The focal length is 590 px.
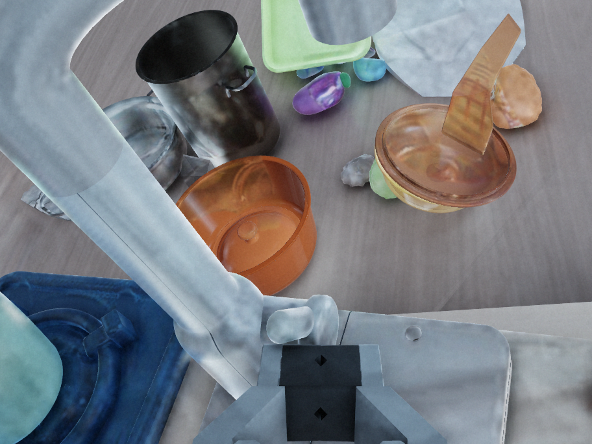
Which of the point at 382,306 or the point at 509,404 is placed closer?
the point at 509,404

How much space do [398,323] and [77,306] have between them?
0.141m

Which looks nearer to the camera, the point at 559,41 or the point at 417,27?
the point at 559,41

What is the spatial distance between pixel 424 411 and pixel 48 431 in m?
0.134

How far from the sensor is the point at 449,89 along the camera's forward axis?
41.9 cm

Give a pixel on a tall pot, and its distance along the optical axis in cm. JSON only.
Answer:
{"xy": [241, 116], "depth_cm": 40.4}

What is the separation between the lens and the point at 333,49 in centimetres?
46.5

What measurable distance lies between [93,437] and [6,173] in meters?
0.397

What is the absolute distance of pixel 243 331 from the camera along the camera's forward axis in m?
0.153

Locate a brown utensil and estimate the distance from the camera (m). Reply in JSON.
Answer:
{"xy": [465, 112], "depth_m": 0.340}

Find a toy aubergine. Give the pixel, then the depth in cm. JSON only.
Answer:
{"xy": [328, 93], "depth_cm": 43.4}

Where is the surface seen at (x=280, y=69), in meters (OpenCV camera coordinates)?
(-0.012, -0.119, 0.470)

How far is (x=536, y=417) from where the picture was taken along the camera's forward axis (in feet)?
0.561

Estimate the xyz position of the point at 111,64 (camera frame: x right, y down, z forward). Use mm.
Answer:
(-180, -154, 597)

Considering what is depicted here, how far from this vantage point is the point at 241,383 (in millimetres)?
167

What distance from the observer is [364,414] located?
0.131m

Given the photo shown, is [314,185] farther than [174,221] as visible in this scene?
Yes

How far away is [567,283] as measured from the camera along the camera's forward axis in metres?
0.306

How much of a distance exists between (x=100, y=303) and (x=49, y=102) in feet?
0.544

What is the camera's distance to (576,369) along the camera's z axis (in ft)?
0.575
